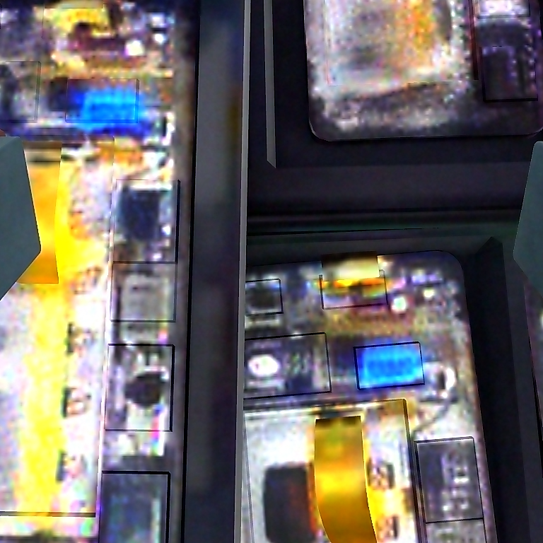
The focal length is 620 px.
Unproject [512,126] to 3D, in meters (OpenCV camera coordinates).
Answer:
(0.075, -0.045, 0.194)

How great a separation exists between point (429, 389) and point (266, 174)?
78 millimetres

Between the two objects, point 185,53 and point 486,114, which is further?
point 486,114

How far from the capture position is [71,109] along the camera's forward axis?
0.546ft

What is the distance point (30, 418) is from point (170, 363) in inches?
1.51

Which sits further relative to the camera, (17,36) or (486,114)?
(486,114)

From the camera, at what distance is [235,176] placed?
0.499ft

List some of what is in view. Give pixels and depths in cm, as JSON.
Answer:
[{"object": "black tray", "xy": [207, 478], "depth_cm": 14.2}]

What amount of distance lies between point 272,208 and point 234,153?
31 mm

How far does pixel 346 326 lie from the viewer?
0.18m

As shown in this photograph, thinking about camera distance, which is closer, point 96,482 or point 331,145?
point 96,482

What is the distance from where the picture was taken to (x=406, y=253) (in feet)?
0.61

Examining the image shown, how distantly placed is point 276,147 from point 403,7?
2.42 inches

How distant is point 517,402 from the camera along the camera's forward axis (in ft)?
0.55

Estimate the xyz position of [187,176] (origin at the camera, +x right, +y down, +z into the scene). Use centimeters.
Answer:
(-2.2, -2.5, 16.4)

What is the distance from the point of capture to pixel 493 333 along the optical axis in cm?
18.1

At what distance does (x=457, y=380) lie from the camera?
0.18 metres

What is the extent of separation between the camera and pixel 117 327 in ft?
0.52
